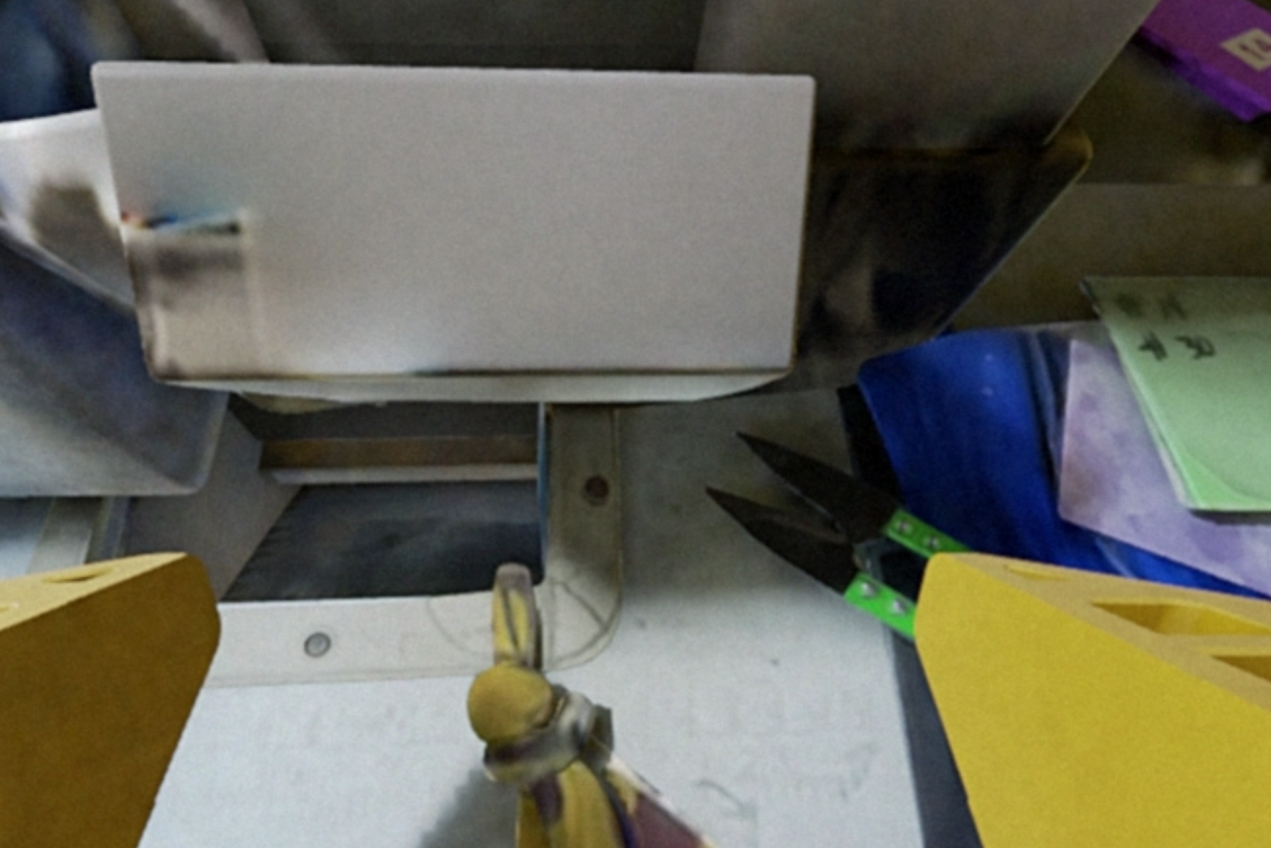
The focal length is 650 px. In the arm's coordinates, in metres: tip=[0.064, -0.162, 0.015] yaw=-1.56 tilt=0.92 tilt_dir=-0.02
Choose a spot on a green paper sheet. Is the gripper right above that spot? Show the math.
Green paper sheet: pixel (1221, 410)
Spot straight below the gripper: (570, 651)
Gap right in the picture ~ 0.155 m
Gap up in the picture ~ 0.054 m
Picture right, in the arm's axes = (cos(yaw), sin(yaw)) = (cos(-1.56), sin(-1.56)) = (0.011, -1.000)
Picture up, in the arm's axes = (-sin(yaw), cos(yaw)) = (1.000, 0.011)
Move = gap right * picture right + gap up * picture up = 0.155 * (0.011, -1.000) + 0.054 * (1.000, 0.011) = (0.056, -0.154) m
New position = tip + move = (0.064, -0.162) + (0.056, -0.154) = (0.120, -0.316) m
Distance to move = sqrt(0.056**2 + (-0.154)**2) = 0.164 m
Lined up (within 0.02 m)? 0.164 >= 0.02, so no
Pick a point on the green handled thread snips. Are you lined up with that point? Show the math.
Green handled thread snips: pixel (876, 519)
Spot straight below the gripper: (570, 651)
Gap right in the picture ~ 0.071 m
Gap up in the picture ~ 0.030 m
Picture right, in the arm's axes = (cos(yaw), sin(yaw)) = (cos(-1.56), sin(-1.56)) = (0.011, -1.000)
Picture up, in the arm's axes = (-sin(yaw), cos(yaw)) = (1.000, 0.011)
Move = gap right * picture right + gap up * picture up = 0.071 * (0.011, -1.000) + 0.030 * (1.000, 0.011) = (0.031, -0.071) m
New position = tip + move = (0.064, -0.162) + (0.031, -0.071) = (0.095, -0.233) m
Distance to move = sqrt(0.031**2 + (-0.071)**2) = 0.077 m
Lined up (within 0.02 m)? 0.077 >= 0.02, so no
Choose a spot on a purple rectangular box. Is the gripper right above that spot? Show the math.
Purple rectangular box: pixel (1203, 38)
Spot straight below the gripper: (570, 651)
Gap right in the picture ~ 0.227 m
Gap up in the picture ~ 0.218 m
Picture right, in the arm's axes = (cos(yaw), sin(yaw)) = (cos(-1.56), sin(-1.56)) = (0.011, -1.000)
Picture up, in the arm's axes = (-sin(yaw), cos(yaw)) = (1.000, 0.011)
Move = gap right * picture right + gap up * picture up = 0.227 * (0.011, -1.000) + 0.218 * (1.000, 0.011) = (0.220, -0.225) m
New position = tip + move = (0.064, -0.162) + (0.220, -0.225) = (0.284, -0.387) m
Distance to move = sqrt(0.220**2 + (-0.225)**2) = 0.315 m
Lined up (within 0.02 m)? 0.315 >= 0.02, so no
